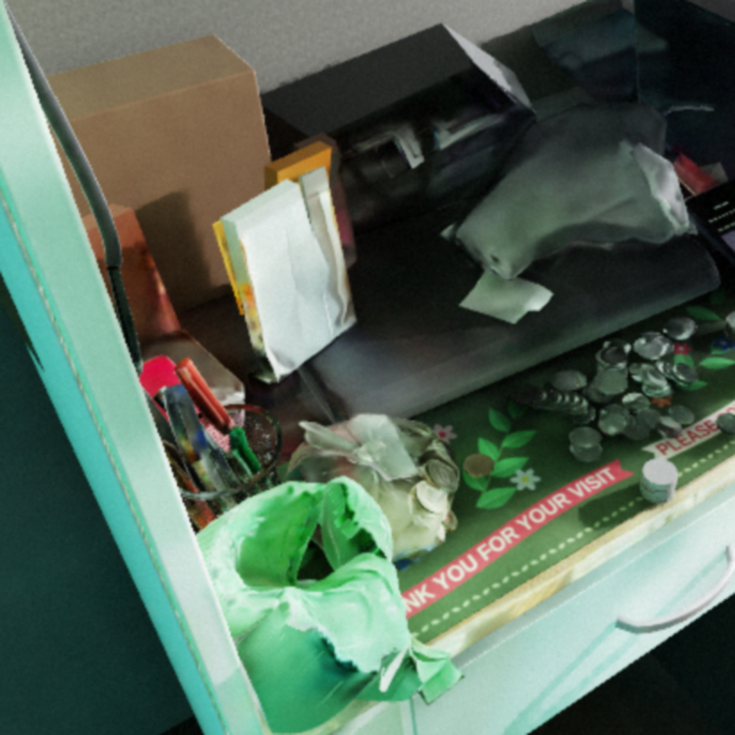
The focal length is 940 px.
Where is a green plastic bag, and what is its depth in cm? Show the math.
Location: (258, 546)
Endpoints: (263, 493), (365, 700)
Size in the image = √((365 − 263)² + (700 − 493)²) = 231 px
True size ≈ 13.9 cm
Distance from the camera = focal length × true size ÷ size in the image = 940 × 13.9 ÷ 231 = 56.6 cm
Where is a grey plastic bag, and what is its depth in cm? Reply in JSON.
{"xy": [560, 161], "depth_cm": 89.4}
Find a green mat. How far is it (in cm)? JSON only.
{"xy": [551, 487], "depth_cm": 68.8}
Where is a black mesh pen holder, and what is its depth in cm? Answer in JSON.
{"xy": [270, 460], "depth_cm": 57.6}
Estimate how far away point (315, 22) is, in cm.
91.3
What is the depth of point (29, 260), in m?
0.296
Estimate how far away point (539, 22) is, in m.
1.033
